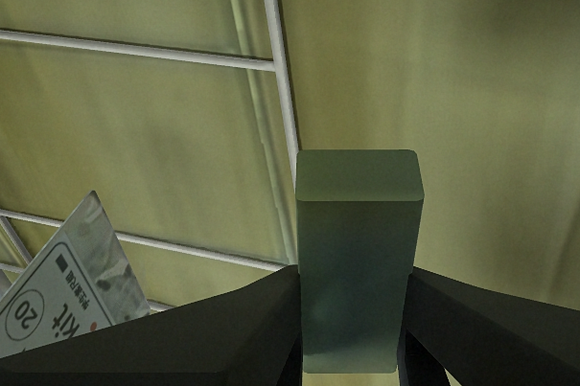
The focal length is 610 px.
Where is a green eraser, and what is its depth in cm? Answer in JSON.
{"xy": [373, 227], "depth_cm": 9.2}
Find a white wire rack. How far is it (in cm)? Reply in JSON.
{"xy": [270, 1], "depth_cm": 20.2}
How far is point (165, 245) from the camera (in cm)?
33.2
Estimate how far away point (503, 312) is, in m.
0.065
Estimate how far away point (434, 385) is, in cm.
10.1
